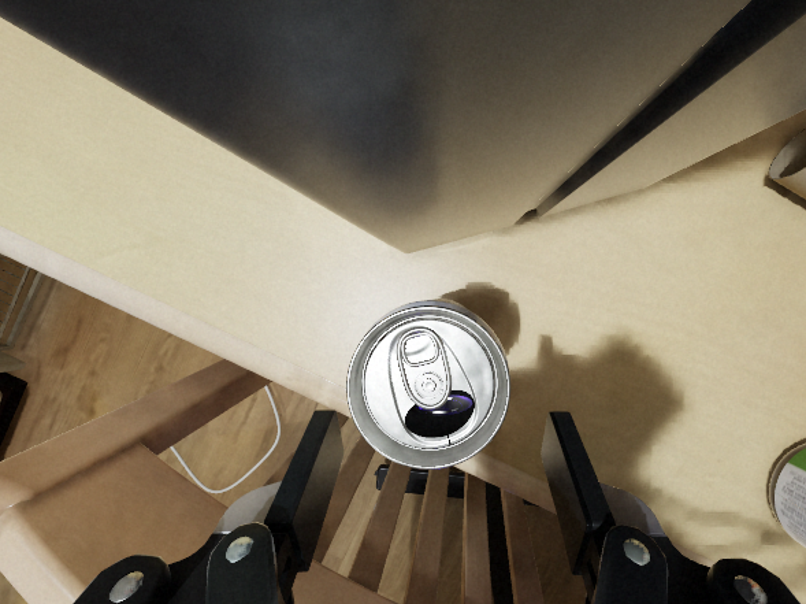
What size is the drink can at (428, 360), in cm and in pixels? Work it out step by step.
Actual size ≈ 5.6 cm
Edges: (428, 299), (428, 469)
Size in pixels = 469 − 299 = 170 px
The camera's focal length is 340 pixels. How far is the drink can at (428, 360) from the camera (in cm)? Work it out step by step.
Depth = focal length × actual size ÷ size in pixels = 340 × 5.6 ÷ 170 = 11.2 cm
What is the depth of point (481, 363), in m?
0.12
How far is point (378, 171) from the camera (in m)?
0.08
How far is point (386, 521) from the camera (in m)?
0.30
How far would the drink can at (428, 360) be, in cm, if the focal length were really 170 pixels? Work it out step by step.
Depth = focal length × actual size ÷ size in pixels = 170 × 5.6 ÷ 170 = 5.6 cm
